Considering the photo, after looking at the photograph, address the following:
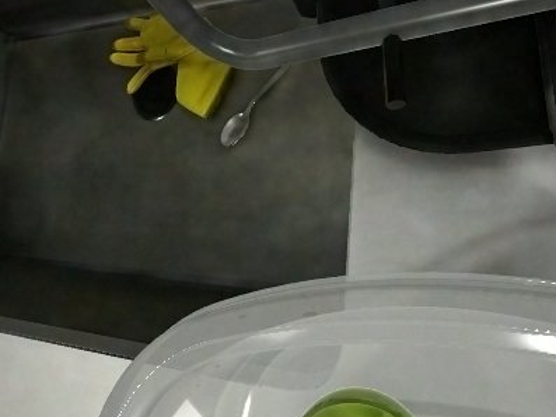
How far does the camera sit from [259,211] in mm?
403

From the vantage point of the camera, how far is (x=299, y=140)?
39.3 cm

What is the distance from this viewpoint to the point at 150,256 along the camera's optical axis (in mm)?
470

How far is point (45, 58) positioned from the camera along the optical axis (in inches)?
24.84

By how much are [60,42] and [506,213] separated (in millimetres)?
739

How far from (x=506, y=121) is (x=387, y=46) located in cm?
6.8

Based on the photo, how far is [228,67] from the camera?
17.41 inches

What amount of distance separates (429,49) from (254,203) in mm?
322

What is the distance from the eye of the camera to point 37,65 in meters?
0.638

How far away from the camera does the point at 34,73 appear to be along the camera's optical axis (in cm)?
63.8

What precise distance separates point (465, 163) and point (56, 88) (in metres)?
0.687

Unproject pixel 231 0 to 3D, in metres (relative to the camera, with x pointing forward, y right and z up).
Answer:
(0.468, -0.055, 0.293)

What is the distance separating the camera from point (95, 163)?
543mm

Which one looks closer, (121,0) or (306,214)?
(306,214)

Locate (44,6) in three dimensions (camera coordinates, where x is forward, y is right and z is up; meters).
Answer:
(0.571, -0.346, 0.311)

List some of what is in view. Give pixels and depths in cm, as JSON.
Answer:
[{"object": "teaspoon", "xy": [230, 132], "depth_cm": 43.6}, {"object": "yellow rubber glove", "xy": [202, 73], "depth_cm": 45.6}]

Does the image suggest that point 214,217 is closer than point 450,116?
No

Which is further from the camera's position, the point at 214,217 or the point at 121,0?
the point at 121,0
